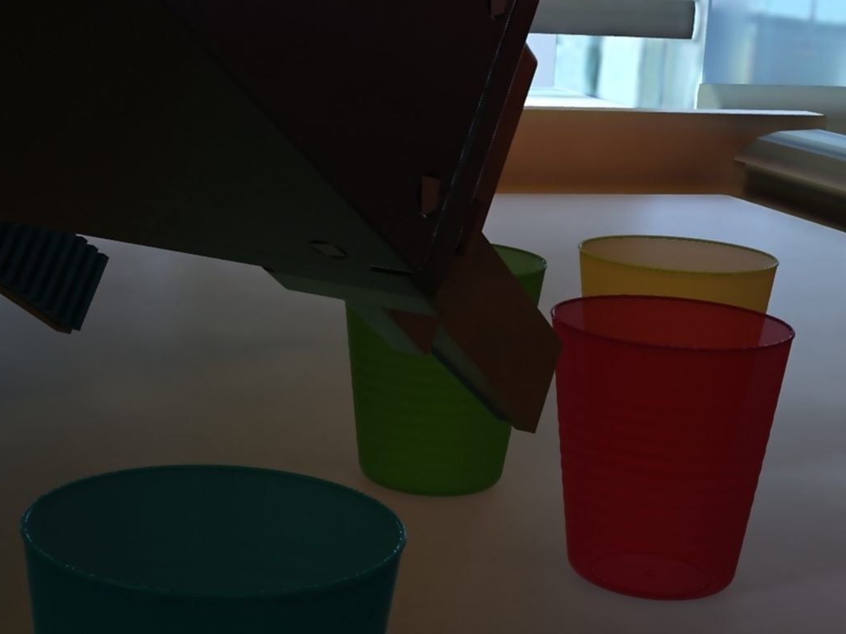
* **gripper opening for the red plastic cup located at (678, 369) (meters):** 0.062
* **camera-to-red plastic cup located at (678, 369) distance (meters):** 0.516
